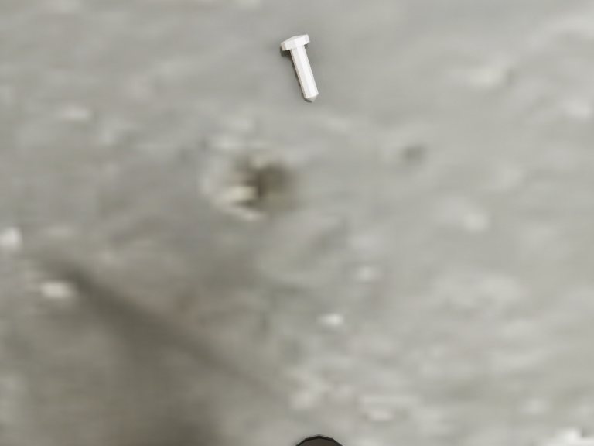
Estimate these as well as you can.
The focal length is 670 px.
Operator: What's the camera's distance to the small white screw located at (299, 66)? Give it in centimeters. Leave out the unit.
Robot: 10.9
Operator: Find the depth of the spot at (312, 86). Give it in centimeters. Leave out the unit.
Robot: 11.0
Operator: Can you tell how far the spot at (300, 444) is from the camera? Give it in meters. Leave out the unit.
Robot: 0.125
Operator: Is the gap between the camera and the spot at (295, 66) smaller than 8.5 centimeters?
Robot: No.
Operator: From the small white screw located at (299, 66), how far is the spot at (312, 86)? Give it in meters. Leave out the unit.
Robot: 0.004
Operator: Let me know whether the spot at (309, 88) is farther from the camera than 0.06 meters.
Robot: Yes.
